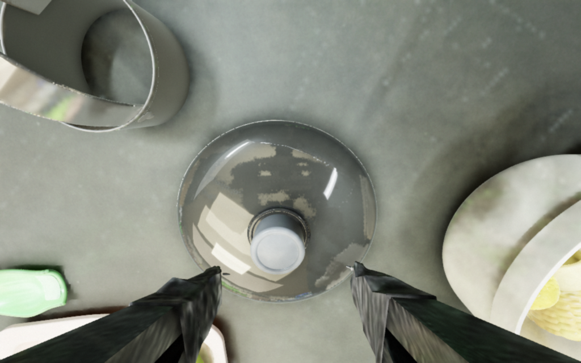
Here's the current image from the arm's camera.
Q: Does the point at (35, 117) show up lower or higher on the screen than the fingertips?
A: Higher
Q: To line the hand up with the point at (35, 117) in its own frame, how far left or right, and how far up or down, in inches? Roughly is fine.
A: Left: 5 inches, then up: 2 inches
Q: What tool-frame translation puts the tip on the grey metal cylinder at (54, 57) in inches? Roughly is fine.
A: Left: 4 inches, then up: 3 inches, then forward: 1 inch
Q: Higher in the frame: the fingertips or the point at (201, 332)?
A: The fingertips
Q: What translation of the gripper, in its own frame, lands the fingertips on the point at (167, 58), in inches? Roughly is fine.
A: Left: 2 inches, then up: 3 inches, then forward: 1 inch
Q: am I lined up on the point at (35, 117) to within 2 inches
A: No
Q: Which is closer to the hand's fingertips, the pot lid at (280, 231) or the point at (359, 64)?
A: The pot lid at (280, 231)
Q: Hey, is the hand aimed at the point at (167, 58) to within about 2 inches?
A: No
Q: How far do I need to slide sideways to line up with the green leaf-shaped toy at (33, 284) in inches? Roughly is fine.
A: Left: 6 inches
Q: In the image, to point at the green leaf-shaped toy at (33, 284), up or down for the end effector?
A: Down
